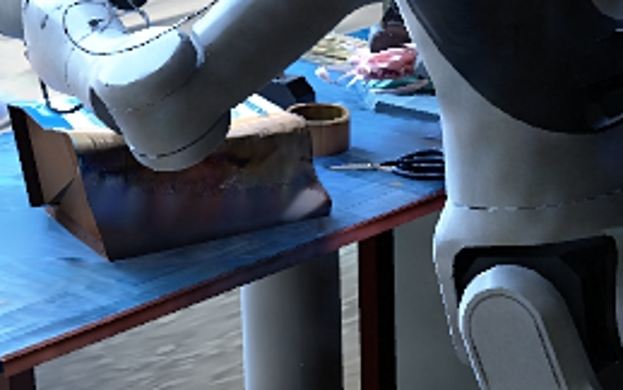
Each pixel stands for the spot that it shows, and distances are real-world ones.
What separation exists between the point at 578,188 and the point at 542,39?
6.67 inches

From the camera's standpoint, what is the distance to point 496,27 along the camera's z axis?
7.994 ft

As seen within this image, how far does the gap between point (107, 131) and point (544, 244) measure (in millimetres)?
520

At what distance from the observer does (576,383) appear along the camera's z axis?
250.6cm

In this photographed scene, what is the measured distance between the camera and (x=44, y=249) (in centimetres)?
275.1

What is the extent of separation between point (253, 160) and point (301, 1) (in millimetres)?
497

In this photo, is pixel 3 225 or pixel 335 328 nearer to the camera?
pixel 3 225

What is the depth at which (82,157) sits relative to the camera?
8.642 ft

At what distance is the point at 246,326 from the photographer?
3.762 meters

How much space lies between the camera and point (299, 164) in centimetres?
275.8

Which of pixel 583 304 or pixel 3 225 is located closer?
pixel 583 304

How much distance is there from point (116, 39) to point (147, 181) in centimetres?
38.8

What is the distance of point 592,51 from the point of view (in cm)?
246.7

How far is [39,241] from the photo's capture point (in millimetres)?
2775

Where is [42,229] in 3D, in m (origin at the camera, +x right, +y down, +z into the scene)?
(-0.316, 0.041, 2.814)

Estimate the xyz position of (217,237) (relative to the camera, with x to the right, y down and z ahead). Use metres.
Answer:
(-0.108, 0.049, 2.758)

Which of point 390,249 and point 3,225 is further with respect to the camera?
point 390,249
